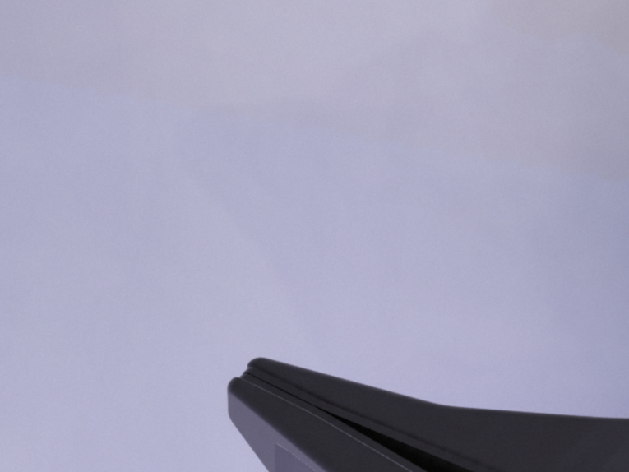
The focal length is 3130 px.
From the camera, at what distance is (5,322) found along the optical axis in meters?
0.56

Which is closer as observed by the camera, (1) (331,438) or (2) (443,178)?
(1) (331,438)

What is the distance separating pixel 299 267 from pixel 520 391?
1.72 inches

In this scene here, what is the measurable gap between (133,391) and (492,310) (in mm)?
70

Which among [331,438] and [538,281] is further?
[538,281]

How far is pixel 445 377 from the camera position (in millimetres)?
539

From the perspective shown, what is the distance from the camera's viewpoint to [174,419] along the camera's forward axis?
0.56m

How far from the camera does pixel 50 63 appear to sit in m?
0.52

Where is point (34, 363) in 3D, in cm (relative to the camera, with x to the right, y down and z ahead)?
(-5.0, 2.3, 55.9)

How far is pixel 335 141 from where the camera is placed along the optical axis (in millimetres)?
515

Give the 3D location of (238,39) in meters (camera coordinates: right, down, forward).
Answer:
(-0.012, -0.032, 0.508)

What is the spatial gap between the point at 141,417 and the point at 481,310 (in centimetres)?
7.0

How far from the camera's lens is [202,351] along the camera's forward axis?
0.55 m

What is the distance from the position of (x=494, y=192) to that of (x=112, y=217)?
0.222ft

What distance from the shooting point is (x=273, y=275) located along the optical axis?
53.5cm

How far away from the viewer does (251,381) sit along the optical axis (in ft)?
1.31

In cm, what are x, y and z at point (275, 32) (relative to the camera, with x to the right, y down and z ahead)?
(-0.6, -3.3, 50.5)

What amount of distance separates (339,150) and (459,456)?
0.512 feet

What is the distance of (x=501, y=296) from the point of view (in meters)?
0.53

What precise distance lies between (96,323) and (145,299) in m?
0.01
